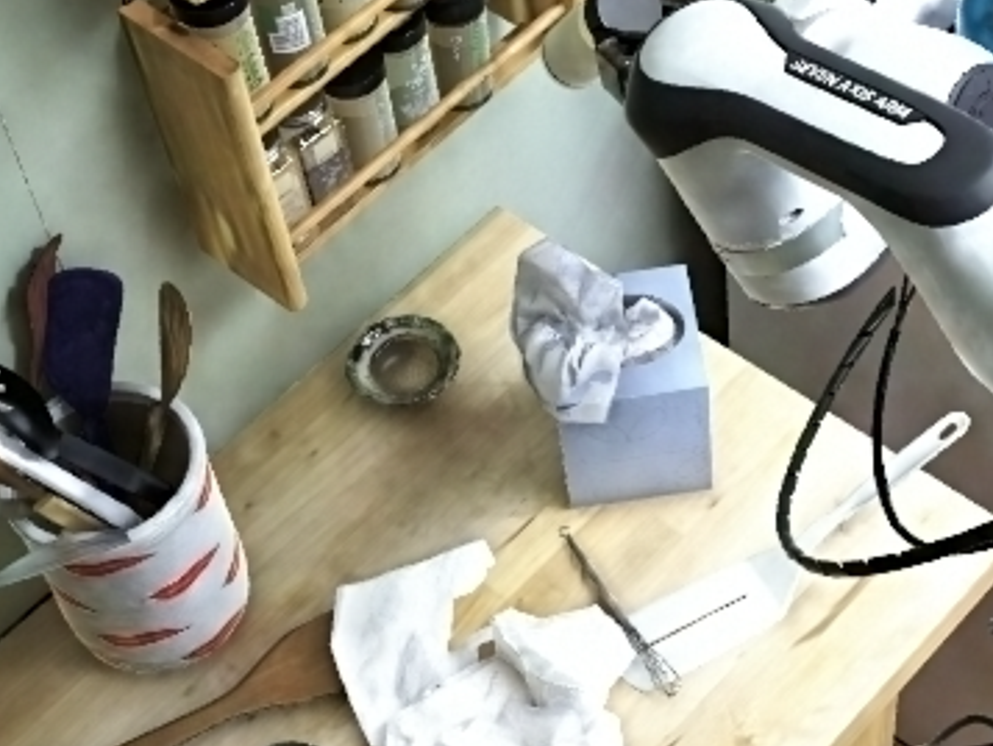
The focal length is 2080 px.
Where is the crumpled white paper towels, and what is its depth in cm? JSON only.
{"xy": [490, 722], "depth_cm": 148.5}
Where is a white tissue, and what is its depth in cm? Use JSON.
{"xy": [560, 288], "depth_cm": 151.5}
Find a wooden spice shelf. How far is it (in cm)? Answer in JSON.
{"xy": [229, 154], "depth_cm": 134.9}
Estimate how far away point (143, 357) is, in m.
1.522
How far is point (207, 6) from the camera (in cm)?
128.5
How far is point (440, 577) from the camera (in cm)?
156.1
